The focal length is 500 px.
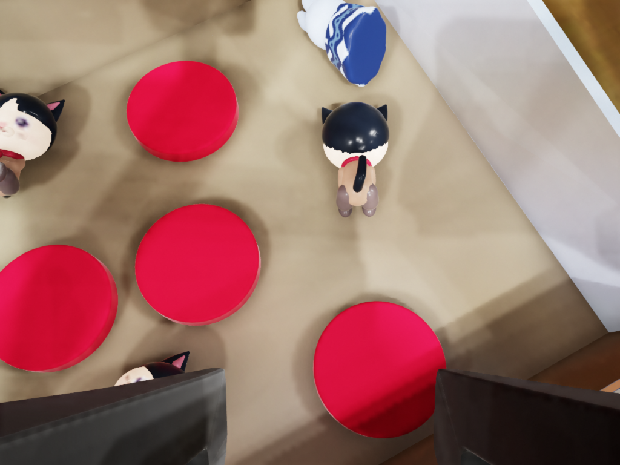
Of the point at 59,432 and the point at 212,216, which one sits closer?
the point at 59,432

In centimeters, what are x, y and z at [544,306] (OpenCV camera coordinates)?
(8.6, 2.7, 18.2)

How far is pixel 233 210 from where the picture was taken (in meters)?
0.195

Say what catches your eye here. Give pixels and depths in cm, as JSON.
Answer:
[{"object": "cat figurine", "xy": [344, 130], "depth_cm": 18.2}]

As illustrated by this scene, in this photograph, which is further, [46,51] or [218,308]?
[46,51]

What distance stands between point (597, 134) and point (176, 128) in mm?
149

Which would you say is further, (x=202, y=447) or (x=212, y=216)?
(x=212, y=216)

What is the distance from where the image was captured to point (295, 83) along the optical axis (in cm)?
21.5

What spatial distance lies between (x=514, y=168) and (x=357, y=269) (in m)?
0.071

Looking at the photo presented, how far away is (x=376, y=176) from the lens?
20.0cm

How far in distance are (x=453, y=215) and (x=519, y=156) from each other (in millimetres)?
32

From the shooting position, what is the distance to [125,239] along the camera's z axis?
0.625 feet

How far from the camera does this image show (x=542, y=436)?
0.047 m

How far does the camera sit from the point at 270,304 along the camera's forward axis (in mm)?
182

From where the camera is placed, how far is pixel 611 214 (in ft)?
0.511

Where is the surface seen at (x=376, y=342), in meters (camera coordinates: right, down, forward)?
(0.023, 0.038, 0.170)

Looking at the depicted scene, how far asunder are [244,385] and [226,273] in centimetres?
4.0

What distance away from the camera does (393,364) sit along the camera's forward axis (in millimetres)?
167
